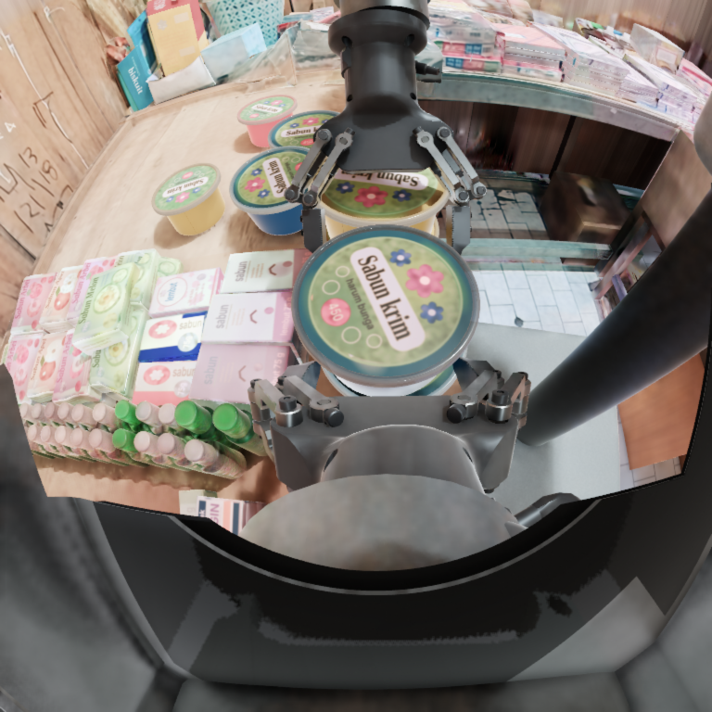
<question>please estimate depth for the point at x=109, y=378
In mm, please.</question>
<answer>286</answer>
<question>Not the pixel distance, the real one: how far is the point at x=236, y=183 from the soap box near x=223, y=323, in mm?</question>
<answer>194</answer>
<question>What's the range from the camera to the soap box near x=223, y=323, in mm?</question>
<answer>284</answer>
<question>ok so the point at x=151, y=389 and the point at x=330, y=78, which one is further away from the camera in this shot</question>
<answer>point at x=330, y=78</answer>
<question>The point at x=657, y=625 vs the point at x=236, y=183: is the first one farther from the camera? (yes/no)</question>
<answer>no</answer>
